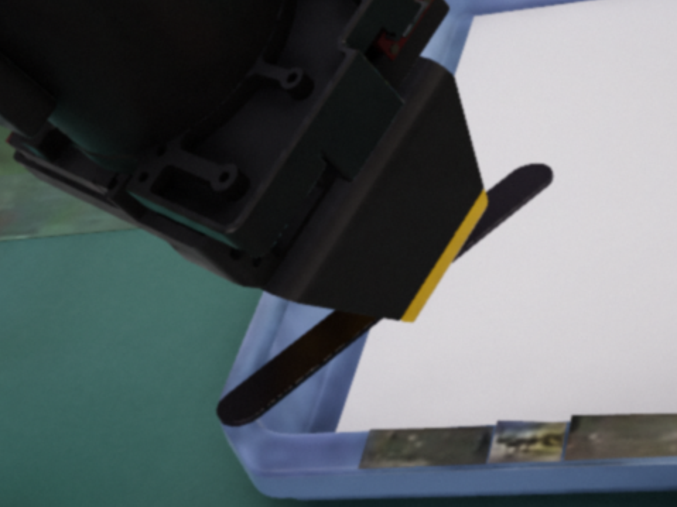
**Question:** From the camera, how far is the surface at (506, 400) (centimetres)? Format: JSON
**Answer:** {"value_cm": 44.0}

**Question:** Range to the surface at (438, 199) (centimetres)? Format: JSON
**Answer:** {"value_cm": 32.2}

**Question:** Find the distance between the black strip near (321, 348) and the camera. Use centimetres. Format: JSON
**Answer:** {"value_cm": 35.5}

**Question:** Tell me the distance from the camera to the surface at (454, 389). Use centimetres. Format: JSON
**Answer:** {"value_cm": 45.2}

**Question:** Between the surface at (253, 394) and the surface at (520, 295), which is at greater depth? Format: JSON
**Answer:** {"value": "surface at (520, 295)"}

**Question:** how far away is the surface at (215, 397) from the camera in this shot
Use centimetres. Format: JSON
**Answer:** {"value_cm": 49.2}

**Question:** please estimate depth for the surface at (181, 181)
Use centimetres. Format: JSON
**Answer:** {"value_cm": 28.3}

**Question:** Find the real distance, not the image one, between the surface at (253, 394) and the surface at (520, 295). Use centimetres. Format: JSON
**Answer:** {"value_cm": 15.4}

